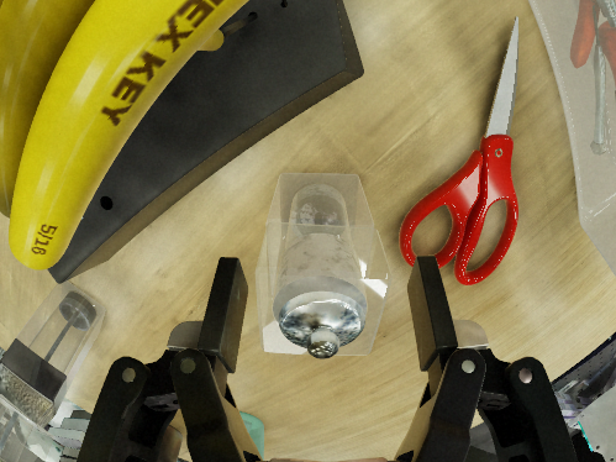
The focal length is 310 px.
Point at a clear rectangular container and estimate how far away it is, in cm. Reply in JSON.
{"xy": [32, 368], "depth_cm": 12.0}
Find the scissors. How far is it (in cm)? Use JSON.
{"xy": [488, 167], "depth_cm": 14.2}
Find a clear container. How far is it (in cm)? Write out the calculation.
Location: (328, 204)
Opposite edges: (272, 200), (366, 200)
Size in pixels = 366 - 272 = 94 px
True size ≈ 3.8 cm
Distance = focal length * true size / size in pixels = 310 * 3.8 / 94 = 12.5 cm
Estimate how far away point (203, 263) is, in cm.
17.8
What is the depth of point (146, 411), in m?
0.079
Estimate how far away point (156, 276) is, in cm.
18.3
